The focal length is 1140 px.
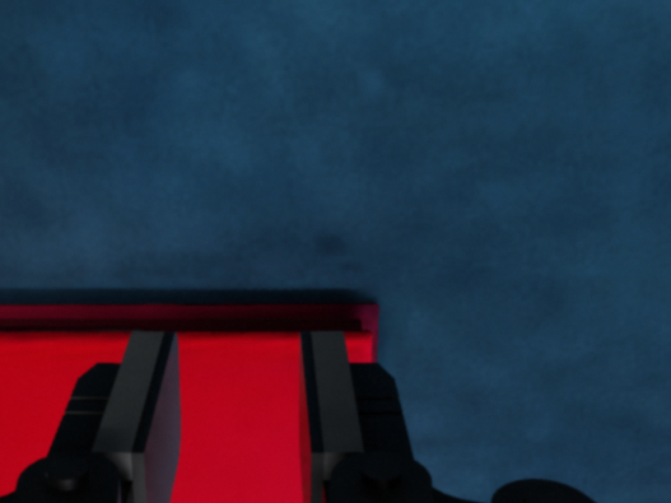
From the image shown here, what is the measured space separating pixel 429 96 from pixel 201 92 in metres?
0.059

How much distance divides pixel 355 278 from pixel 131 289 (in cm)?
6.3

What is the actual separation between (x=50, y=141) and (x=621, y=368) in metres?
0.176

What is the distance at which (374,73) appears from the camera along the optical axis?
29.0 centimetres

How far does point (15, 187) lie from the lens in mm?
301

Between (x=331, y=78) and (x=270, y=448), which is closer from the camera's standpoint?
(x=331, y=78)

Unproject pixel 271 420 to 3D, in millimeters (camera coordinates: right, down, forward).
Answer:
(-18, 48, 327)

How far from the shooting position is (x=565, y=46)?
0.948 ft

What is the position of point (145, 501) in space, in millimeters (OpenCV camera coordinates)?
(-24, 32, 144)

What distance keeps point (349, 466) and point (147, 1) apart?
17.2cm

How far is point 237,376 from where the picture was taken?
0.319m

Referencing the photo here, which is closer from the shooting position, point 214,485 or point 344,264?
point 344,264

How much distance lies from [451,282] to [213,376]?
72mm

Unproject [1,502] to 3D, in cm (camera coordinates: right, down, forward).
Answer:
(-4.1, 3.1, 13.8)

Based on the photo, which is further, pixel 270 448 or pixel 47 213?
pixel 270 448

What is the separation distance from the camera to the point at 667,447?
13.93 inches

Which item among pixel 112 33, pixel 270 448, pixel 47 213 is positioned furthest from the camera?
pixel 270 448

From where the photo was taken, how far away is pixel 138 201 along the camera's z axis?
0.305 meters

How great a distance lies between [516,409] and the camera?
344mm

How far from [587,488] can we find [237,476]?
0.361ft

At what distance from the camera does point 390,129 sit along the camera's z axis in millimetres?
298

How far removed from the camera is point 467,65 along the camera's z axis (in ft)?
0.952

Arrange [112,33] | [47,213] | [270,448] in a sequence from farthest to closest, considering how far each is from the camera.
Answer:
[270,448]
[47,213]
[112,33]
